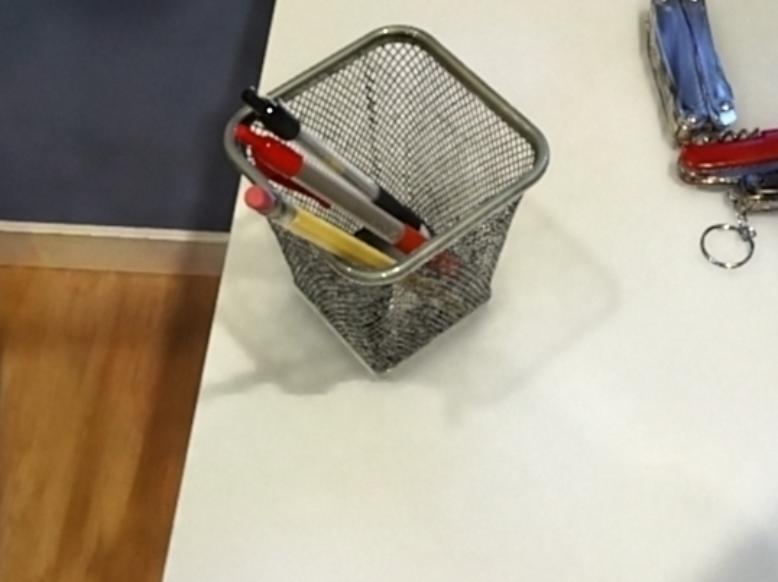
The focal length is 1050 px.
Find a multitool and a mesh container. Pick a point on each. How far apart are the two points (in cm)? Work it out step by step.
Multitool: pixel (689, 85), depth ≈ 53.3 cm
Mesh container: pixel (314, 285), depth ≈ 45.0 cm
Difference in the image plane ≈ 21.2 cm
Depth difference = 53.3 - 45.0 = 8.3 cm
Total distance = √(difference in the image plane² + depth difference²) = √(21.2² + 8.3²) = 22.8 cm
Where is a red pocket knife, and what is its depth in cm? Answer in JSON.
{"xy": [706, 169], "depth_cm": 51.4}
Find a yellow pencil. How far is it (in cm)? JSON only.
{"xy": [297, 215], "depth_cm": 33.4}
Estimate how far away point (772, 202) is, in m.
0.51
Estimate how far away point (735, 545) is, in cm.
44.0
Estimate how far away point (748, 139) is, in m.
0.52
